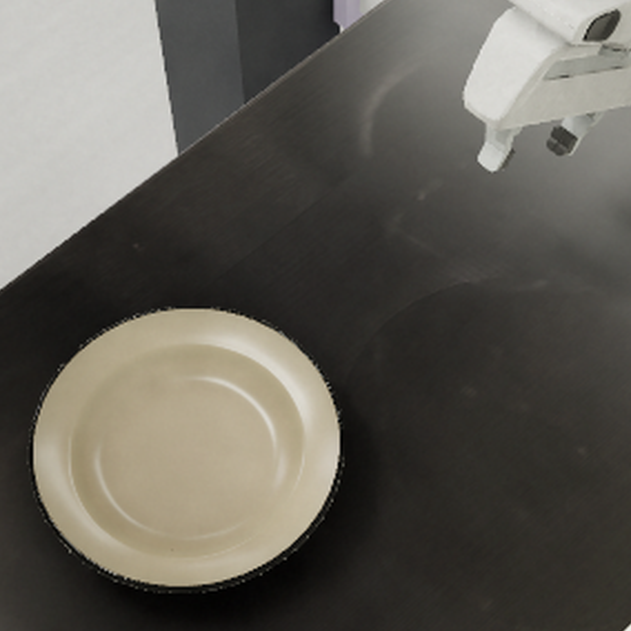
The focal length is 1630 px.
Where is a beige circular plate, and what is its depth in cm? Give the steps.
Position in the image: (209, 472)
Edge pixels: (29, 449), (344, 449)
Size in the image = 344 − 29 = 315 px
Actual size ≈ 22.8 cm
Distance from the camera = focal length × actual size ÷ size in the image = 1630 × 22.8 ÷ 315 = 118.0 cm
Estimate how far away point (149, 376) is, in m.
1.235
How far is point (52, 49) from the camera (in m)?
2.457
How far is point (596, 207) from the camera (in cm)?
132.0
